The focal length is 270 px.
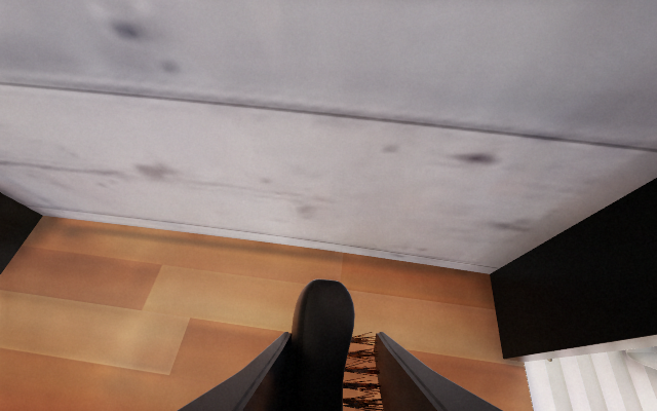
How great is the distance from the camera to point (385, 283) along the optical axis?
0.183m

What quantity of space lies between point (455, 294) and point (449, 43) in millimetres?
160

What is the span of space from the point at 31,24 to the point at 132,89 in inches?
1.02

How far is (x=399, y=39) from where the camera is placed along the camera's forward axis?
6.6 centimetres

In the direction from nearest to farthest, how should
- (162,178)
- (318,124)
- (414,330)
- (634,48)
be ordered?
(634,48)
(318,124)
(162,178)
(414,330)

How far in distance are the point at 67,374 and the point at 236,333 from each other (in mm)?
96

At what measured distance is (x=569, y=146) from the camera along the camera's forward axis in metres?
0.085

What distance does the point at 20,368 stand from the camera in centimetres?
15.7

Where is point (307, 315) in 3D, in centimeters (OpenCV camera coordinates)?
(-0.7, 3.7, 9.1)

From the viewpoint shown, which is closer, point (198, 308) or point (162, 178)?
point (162, 178)

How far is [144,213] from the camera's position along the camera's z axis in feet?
0.591

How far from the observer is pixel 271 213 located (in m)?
0.156

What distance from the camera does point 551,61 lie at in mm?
65

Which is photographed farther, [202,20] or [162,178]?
[162,178]

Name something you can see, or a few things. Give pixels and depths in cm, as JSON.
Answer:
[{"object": "small dark brush", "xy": [319, 390], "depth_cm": 8.1}]

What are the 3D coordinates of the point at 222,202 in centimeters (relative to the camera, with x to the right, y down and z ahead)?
(-6.0, -0.1, 15.4)

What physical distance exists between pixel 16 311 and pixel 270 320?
0.531ft

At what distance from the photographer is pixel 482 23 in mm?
60
